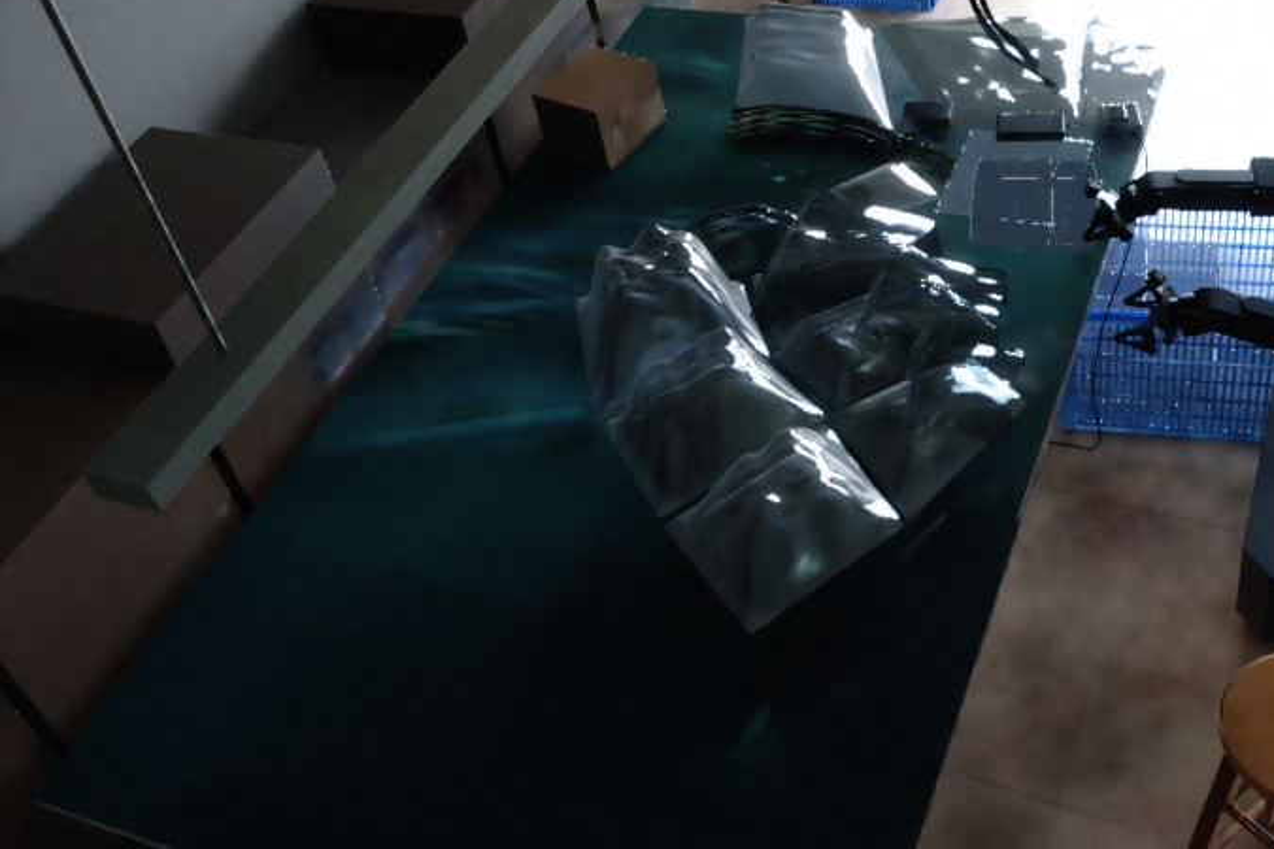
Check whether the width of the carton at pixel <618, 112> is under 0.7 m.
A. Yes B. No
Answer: A. Yes
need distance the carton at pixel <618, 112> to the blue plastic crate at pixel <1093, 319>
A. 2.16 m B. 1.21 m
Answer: B. 1.21 m
